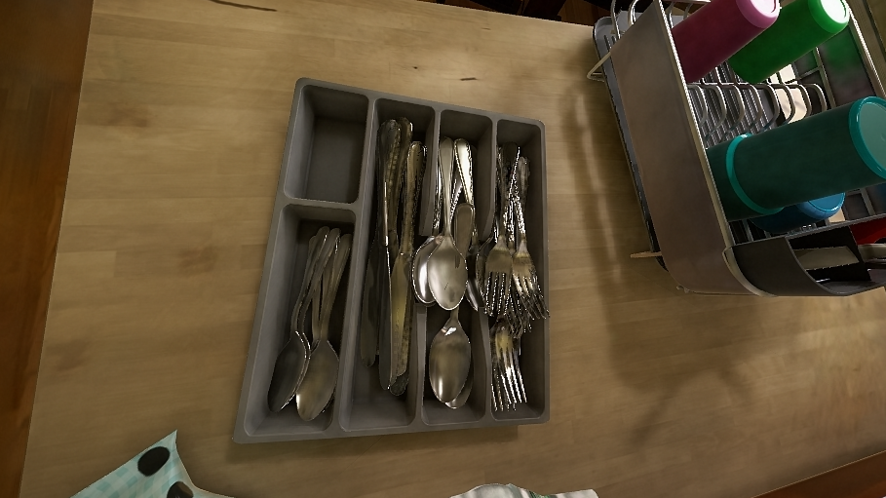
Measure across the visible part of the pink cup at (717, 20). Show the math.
True size ≈ 6.4 cm
Edge pixels: (705, 4), (739, 49)
Apparent size = √((739 − 705)² + (49 − 4)²) = 56 px
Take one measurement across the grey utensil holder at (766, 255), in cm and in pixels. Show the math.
True size ≈ 5.7 cm
Edge pixels: (828, 225), (843, 296)
Apparent size = √((843 − 828)² + (296 − 225)²) = 73 px
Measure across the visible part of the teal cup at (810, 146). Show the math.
True size ≈ 6.8 cm
Edge pixels: (802, 119), (825, 196)
Apparent size = √((825 − 802)² + (196 − 119)²) = 80 px
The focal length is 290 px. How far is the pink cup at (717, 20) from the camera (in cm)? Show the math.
Depth = focal length × true size / apparent size = 290 × 6.4 / 56 = 33.1 cm
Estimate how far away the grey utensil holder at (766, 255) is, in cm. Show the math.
Depth = focal length × true size / apparent size = 290 × 5.7 / 73 = 22.6 cm
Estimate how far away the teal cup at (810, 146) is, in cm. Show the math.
Depth = focal length × true size / apparent size = 290 × 6.8 / 80 = 24.6 cm
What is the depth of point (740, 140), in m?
0.288
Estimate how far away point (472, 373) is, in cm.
28.9
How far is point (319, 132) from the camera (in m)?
0.310
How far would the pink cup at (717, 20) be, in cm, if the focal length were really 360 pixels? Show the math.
Depth = focal length × true size / apparent size = 360 × 6.4 / 56 = 41.1 cm
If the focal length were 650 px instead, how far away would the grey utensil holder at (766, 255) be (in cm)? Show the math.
Depth = focal length × true size / apparent size = 650 × 5.7 / 73 = 50.8 cm
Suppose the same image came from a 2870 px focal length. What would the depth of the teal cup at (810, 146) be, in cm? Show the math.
Depth = focal length × true size / apparent size = 2870 × 6.8 / 80 = 243.9 cm
